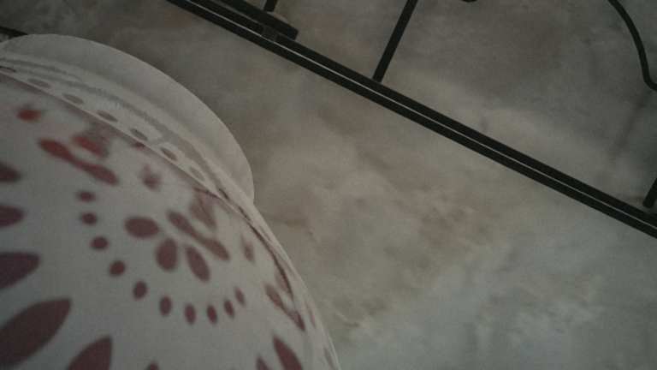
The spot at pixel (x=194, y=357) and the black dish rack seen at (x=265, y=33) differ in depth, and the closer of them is the spot at pixel (x=194, y=357).
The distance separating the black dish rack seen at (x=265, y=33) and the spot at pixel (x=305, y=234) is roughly 89 mm.
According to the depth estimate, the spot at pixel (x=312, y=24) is 247 mm from the camera.
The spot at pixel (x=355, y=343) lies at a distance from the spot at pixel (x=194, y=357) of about 202 mm.
